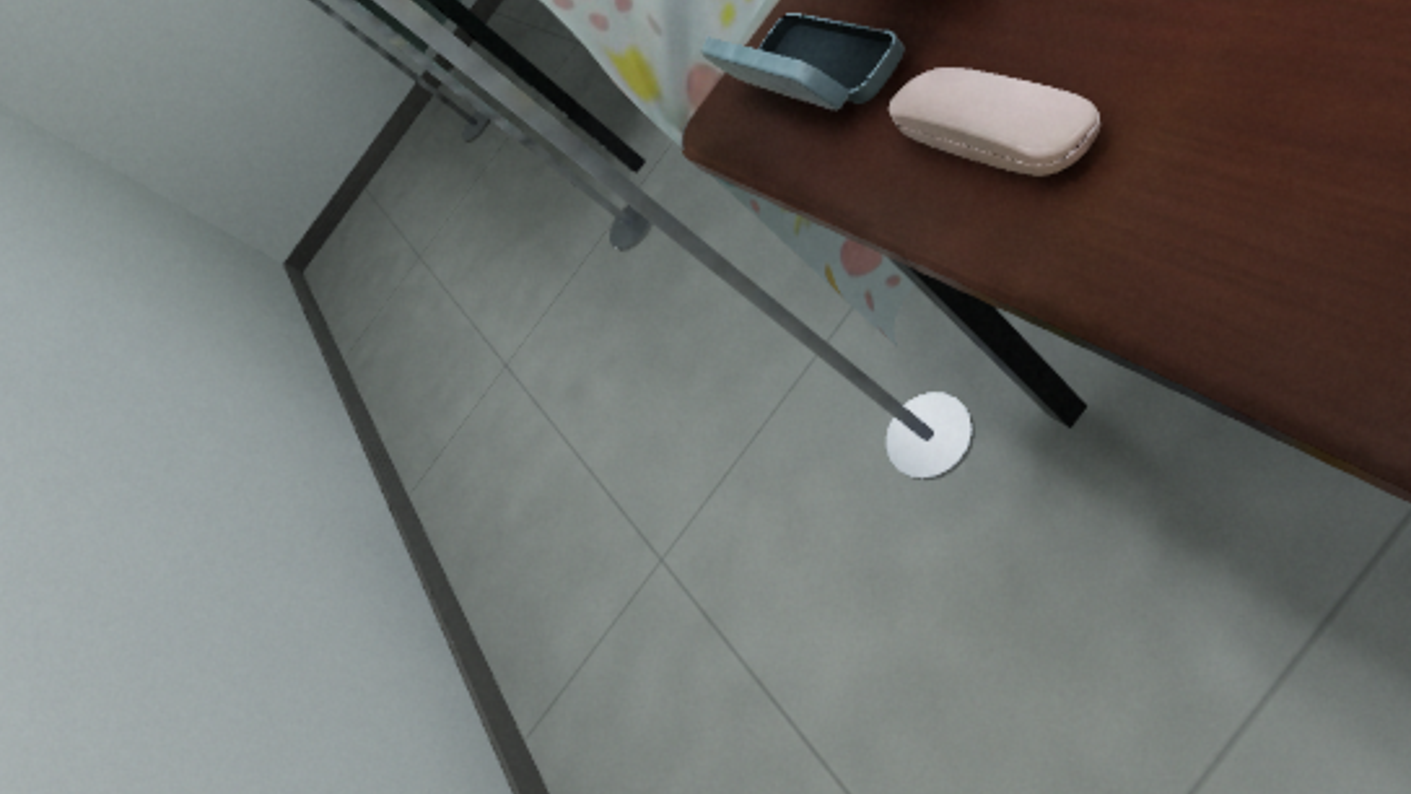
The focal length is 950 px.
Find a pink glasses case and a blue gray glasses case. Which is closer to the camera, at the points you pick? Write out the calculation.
Pink glasses case: pixel (1031, 125), depth ≈ 60.8 cm
Blue gray glasses case: pixel (846, 63), depth ≈ 82.2 cm
Comparison: 60.8 < 82.2
Closer: pink glasses case
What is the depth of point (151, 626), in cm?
134.3
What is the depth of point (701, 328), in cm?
194.0
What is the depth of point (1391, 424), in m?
0.43
